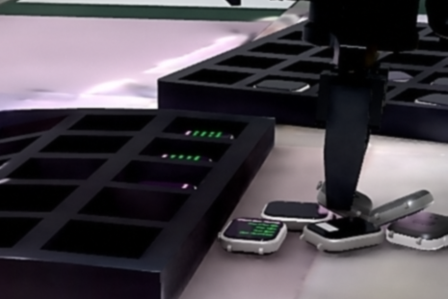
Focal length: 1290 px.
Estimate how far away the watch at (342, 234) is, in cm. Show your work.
Actual size ≈ 4.8 cm
Edges: (305, 241), (381, 228)
Apparent size = √((381 - 305)² + (241 - 228)²) = 77 px
Depth = focal length · actual size / apparent size = 1290 · 4.8 / 77 = 80.4 cm
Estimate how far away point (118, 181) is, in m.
0.88
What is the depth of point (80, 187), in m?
0.84
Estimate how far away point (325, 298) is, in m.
0.73
